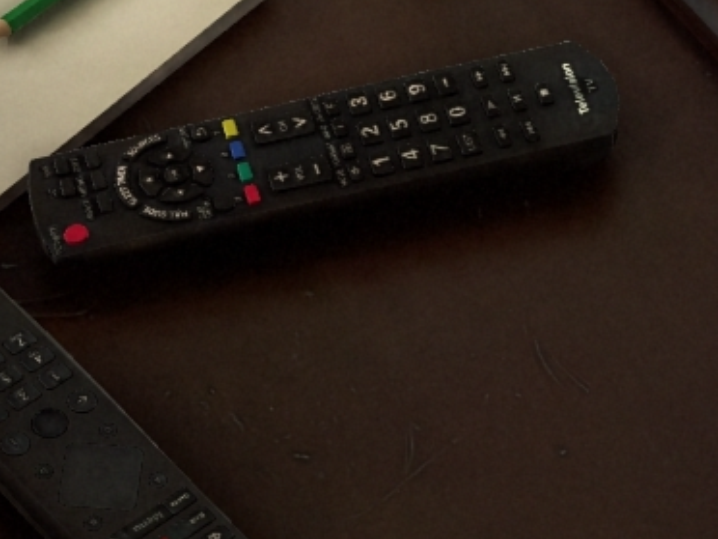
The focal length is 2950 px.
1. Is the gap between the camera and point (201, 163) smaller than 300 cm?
Yes
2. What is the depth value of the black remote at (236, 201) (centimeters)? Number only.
102
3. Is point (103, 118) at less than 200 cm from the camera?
Yes
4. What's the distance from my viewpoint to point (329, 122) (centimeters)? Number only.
104
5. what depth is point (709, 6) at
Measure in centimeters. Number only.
109
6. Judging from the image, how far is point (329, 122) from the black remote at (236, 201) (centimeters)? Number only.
5
